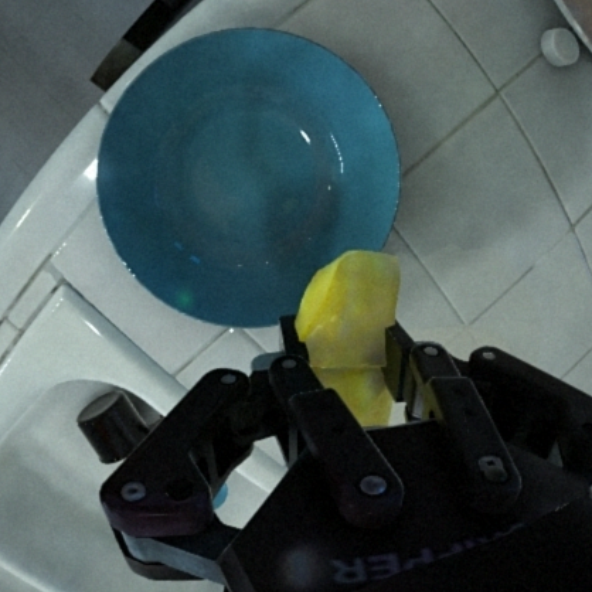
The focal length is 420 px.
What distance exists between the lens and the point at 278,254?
0.784 ft

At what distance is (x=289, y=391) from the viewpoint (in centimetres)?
11.0

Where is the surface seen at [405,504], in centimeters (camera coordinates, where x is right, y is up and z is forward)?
(2.2, -4.1, 7.5)

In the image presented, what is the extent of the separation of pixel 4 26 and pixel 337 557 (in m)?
1.418

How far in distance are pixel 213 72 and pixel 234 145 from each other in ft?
0.141

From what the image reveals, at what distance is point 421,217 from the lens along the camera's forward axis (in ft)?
0.817

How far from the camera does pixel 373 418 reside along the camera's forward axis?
0.163 metres

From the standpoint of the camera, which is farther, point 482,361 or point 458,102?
point 458,102

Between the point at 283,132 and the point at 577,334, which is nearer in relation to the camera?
the point at 283,132

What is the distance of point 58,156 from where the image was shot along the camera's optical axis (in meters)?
0.211

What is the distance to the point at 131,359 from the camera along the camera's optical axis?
255 millimetres

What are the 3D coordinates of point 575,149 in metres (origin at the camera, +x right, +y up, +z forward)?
(0.198, 0.103, 0.243)

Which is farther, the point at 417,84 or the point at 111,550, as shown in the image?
the point at 111,550

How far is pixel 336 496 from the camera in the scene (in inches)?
2.93

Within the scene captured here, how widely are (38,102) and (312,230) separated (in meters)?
1.135

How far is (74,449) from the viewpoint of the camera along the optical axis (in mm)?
511

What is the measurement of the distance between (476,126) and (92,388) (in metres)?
0.493
